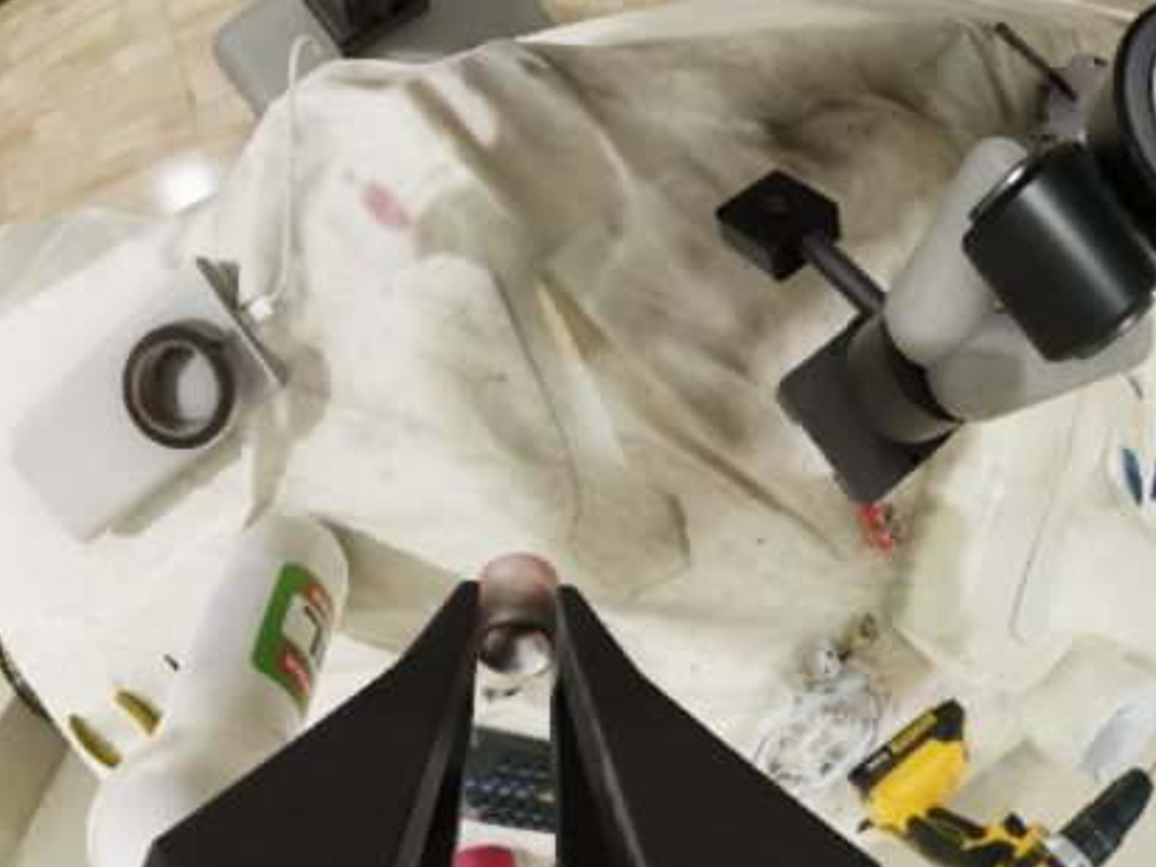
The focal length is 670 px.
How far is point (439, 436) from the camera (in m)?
0.32
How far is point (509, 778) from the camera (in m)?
0.37
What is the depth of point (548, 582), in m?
0.11
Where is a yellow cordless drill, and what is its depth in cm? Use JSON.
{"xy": [1036, 859], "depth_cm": 30.6}
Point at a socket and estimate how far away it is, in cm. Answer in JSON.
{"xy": [520, 621], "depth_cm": 10.3}
